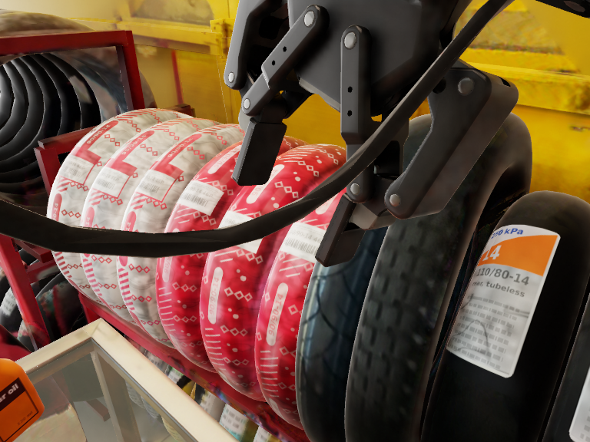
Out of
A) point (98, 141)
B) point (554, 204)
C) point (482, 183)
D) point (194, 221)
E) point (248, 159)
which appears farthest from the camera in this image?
point (98, 141)

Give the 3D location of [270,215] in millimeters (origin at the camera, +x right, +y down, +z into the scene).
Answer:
(-6, -1, 110)

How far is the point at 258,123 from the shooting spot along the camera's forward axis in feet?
0.735

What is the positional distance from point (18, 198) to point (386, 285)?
1.142 m

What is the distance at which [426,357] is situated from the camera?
1.471 feet

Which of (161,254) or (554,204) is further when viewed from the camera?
(554,204)

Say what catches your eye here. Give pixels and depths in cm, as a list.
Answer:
- scooter tire (508, 381): 43.4 cm

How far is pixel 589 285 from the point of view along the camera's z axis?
2.269 ft

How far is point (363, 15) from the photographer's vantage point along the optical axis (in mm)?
168

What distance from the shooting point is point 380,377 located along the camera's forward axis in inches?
17.77

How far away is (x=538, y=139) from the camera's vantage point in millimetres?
876

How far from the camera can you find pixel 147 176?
80.6 cm

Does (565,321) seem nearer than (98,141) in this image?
Yes

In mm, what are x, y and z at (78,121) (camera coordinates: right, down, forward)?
(-708, -327, 1489)

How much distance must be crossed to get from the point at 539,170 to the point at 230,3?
96.6 cm

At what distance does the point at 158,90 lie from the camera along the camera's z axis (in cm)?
167.4

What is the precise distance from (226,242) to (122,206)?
802mm

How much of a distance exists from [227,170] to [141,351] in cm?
72.6
